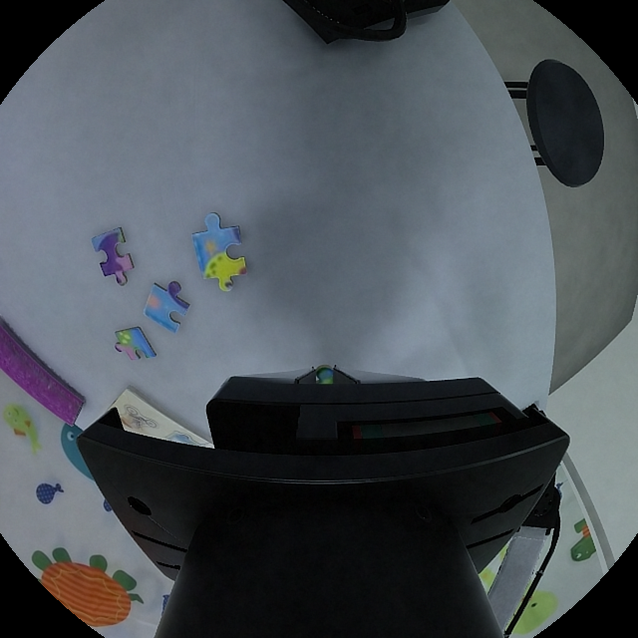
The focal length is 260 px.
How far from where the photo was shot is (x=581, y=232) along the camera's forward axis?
856 mm

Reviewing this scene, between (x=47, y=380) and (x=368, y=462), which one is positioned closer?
(x=368, y=462)

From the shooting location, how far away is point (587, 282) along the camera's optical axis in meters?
1.028

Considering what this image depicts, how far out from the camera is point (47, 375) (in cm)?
18.7

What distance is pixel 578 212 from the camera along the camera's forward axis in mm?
798

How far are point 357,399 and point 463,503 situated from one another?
0.030m

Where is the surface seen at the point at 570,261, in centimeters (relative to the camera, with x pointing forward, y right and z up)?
(95.2, 137.0, 31.2)

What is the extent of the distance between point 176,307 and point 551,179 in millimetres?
1397

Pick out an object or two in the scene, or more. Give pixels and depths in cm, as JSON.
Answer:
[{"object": "purple glitter cylinder", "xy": [32, 385], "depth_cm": 16.4}]

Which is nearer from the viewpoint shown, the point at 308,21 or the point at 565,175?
the point at 308,21

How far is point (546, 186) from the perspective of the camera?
749mm

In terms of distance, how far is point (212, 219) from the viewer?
13.3cm

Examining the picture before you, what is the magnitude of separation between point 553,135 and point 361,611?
69.2cm

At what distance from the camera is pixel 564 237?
878mm

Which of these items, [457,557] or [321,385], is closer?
[457,557]

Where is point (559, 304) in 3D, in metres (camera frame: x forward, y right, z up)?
(1.105, 1.423, 0.085)

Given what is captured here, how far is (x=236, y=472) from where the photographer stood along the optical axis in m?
0.032

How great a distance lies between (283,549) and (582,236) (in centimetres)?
172.4
